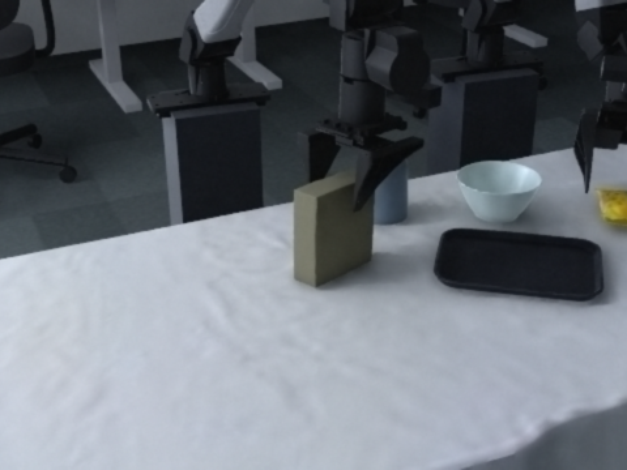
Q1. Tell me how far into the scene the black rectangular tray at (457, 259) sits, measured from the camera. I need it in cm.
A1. 132

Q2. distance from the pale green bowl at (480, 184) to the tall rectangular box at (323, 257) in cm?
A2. 33

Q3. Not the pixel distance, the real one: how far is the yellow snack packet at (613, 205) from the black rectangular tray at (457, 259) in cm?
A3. 24

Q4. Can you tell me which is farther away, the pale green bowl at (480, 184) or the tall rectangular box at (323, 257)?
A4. pale green bowl

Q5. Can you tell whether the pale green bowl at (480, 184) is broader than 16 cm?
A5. no

